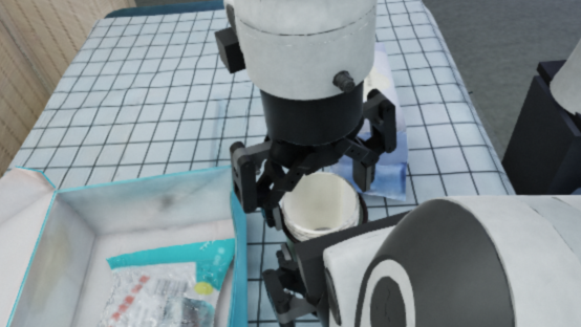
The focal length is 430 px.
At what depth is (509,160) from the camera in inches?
31.49

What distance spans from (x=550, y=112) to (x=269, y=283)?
1.721 feet

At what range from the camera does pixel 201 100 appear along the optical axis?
0.722m

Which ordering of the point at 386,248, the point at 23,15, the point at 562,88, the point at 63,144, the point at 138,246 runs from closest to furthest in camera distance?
the point at 386,248, the point at 138,246, the point at 562,88, the point at 63,144, the point at 23,15

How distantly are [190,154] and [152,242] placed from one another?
0.504ft

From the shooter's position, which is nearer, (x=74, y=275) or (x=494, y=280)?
(x=494, y=280)

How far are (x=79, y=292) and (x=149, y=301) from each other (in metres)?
0.112

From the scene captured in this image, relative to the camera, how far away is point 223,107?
2.297ft

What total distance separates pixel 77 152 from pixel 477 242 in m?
0.649

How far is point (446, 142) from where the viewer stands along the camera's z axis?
600 mm

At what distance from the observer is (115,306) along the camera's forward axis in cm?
42.3

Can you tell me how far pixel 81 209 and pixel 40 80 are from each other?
88.1 cm

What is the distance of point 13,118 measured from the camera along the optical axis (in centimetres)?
102.4

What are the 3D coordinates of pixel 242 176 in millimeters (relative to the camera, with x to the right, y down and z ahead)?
(-36, 10, 325)

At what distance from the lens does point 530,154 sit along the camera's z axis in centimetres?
71.9

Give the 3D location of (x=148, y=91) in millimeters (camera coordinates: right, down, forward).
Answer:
(-251, -127, 753)

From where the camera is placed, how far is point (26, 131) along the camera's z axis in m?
1.071

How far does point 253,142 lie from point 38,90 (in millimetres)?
844

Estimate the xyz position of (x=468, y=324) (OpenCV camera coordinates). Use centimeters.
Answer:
(5.5, 5.0, 13.5)

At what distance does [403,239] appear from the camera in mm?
170

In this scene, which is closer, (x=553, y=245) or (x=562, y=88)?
(x=553, y=245)

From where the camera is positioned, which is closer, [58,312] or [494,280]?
[494,280]

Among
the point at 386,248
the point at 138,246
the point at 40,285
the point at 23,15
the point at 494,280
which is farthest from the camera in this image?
the point at 23,15
